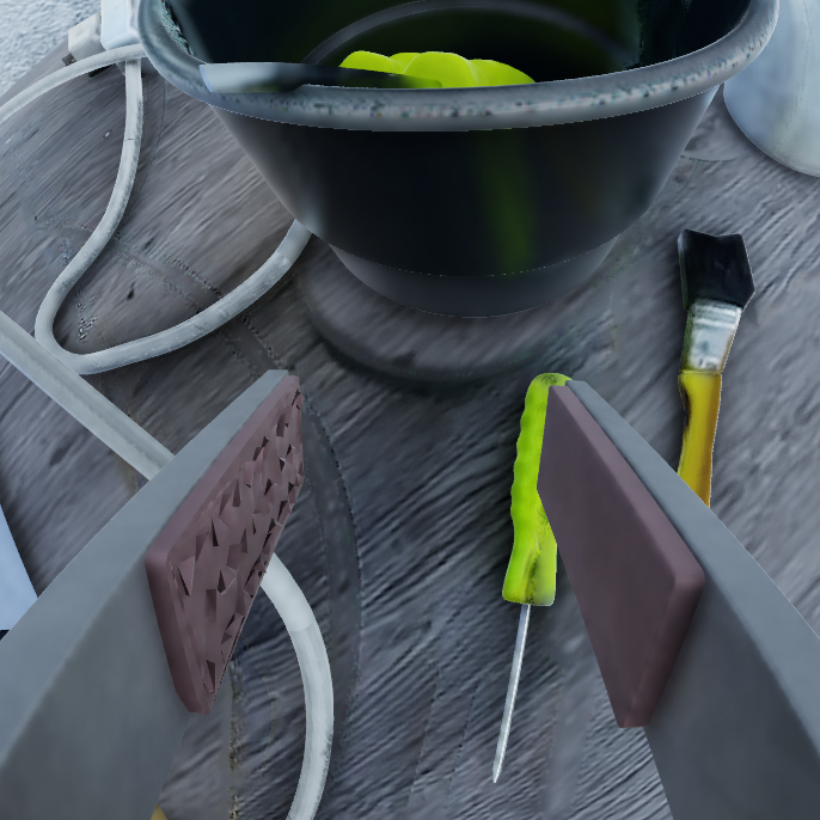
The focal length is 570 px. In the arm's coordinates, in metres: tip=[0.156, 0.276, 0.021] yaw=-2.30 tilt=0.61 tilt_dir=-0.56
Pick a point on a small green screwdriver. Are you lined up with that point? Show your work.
Small green screwdriver: at (530, 526)
Going straight down, the gripper lands at: (454, 503)
Offset right in the image ≈ 0.025 m
Offset up in the image ≈ -0.008 m
Image right, in the arm's axes = (cos(yaw), sin(yaw)) = (cos(-2.30), sin(-2.30)) = (-0.666, -0.746)
Image up, in the arm's axes = (-sin(yaw), cos(yaw)) = (0.746, -0.666)
Move = offset right × image right + offset up × image up = 0.025 × (-0.666, -0.746) + (-0.008) × (0.746, -0.666) = (-0.023, -0.013) m
Target = tip + move = (0.156, 0.276) + (-0.023, -0.013) = (0.133, 0.263) m
Length of the move = √((-0.023)² + (-0.013)²) = 0.026 m
Lined up (within 0.02 m)? 0.026 ≥ 0.02, so no
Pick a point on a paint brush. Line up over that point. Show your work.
Paint brush: at (709, 299)
Going straight down, the gripper lands at: (454, 503)
Offset right in the image ≈ 0.096 m
Offset up in the image ≈ 0.078 m
Image right, in the arm's axes = (cos(yaw), sin(yaw)) = (cos(-2.30), sin(-2.30)) = (-0.666, -0.746)
Image up, in the arm's axes = (-sin(yaw), cos(yaw)) = (0.746, -0.666)
Move = offset right × image right + offset up × image up = 0.096 × (-0.666, -0.746) + 0.078 × (0.746, -0.666) = (-0.006, -0.124) m
Target = tip + move = (0.156, 0.276) + (-0.006, -0.124) = (0.150, 0.152) m
Length of the move = √((-0.006)² + (-0.124)²) = 0.124 m
Lined up before the move (within 0.02 m)? 0.124 ≥ 0.02, so no
